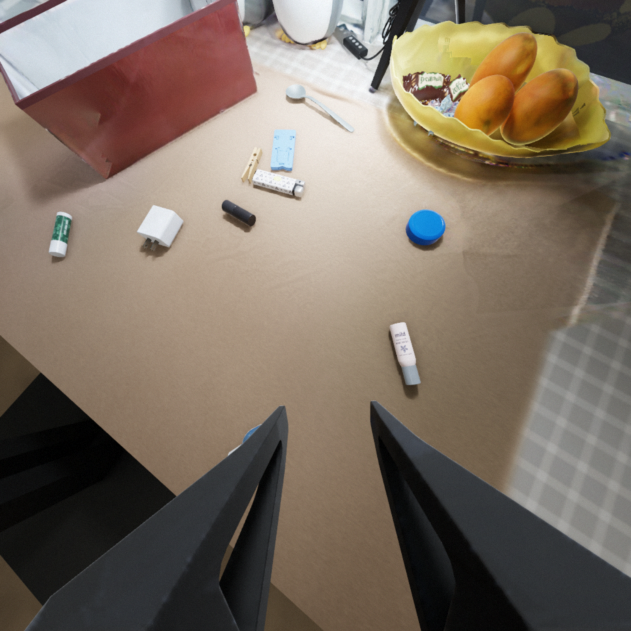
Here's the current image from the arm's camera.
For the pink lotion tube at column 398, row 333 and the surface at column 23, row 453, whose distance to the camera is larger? surface at column 23, row 453
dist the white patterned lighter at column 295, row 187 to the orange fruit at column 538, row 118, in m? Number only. 0.336
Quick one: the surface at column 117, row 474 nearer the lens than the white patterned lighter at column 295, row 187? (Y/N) N
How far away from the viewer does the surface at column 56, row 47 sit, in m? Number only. 0.327
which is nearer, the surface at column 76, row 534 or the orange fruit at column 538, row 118 orange fruit at column 538, row 118
